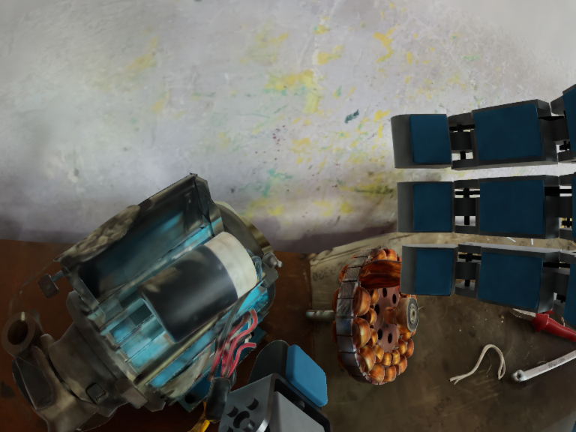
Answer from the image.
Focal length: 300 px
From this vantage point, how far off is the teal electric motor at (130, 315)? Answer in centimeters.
16.9 centimeters

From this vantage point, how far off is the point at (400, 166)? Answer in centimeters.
12.7 centimeters

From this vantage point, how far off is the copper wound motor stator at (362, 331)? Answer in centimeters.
20.4 centimeters

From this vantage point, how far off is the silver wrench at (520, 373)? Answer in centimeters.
24.2 centimeters

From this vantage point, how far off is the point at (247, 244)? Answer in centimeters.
22.3 centimeters

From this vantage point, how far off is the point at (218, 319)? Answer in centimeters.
19.1 centimeters

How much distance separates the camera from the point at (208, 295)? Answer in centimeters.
14.7 centimeters

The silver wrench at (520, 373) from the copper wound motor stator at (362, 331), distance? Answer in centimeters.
25.3 centimeters

